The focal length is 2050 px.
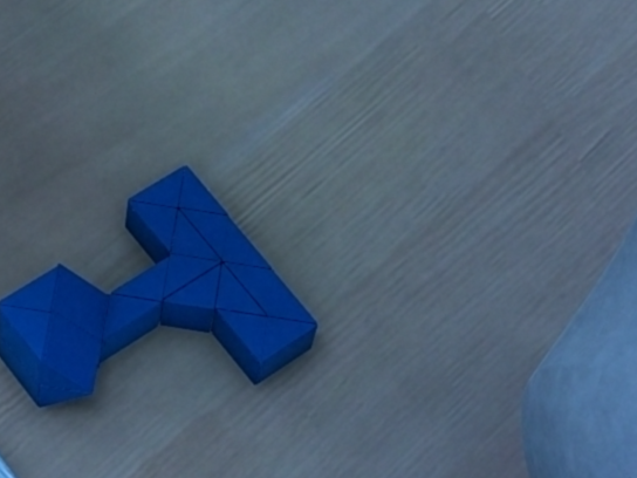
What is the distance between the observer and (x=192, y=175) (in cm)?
95.9

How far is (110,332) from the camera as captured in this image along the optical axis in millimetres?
913

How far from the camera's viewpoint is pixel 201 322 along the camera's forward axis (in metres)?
0.939

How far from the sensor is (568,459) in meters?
0.542

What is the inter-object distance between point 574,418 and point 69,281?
1.327 feet

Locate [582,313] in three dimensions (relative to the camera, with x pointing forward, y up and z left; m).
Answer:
(0.559, -0.020, -0.072)

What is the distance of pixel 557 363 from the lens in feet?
1.805

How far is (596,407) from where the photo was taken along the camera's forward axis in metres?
0.534

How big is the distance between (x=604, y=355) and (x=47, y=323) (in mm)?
397

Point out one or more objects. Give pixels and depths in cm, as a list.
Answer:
- blue toy (242, 305): 92.9 cm

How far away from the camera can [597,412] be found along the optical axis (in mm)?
533

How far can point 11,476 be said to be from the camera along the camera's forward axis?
89.5 cm

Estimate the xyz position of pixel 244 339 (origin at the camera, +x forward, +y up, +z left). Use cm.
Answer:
(92.1, -4.5, 3.3)
